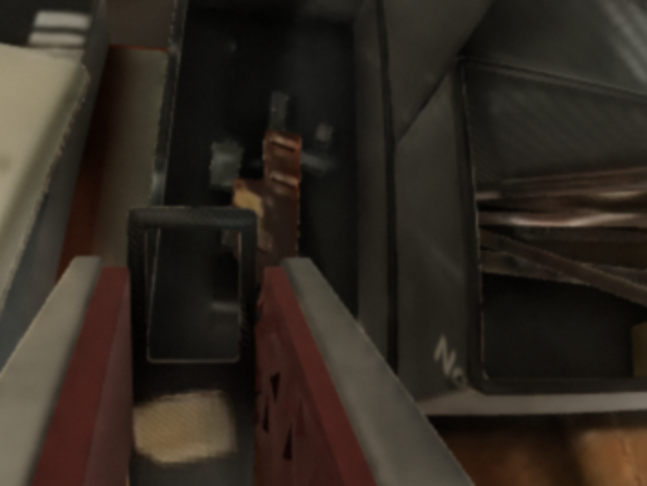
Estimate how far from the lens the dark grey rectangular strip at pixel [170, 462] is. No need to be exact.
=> 8cm
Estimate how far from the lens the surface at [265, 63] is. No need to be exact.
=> 17cm
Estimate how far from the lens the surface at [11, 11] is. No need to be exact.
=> 13cm
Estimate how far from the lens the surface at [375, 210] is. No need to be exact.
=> 15cm
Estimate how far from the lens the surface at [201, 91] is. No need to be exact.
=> 16cm
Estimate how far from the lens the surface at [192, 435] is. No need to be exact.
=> 8cm
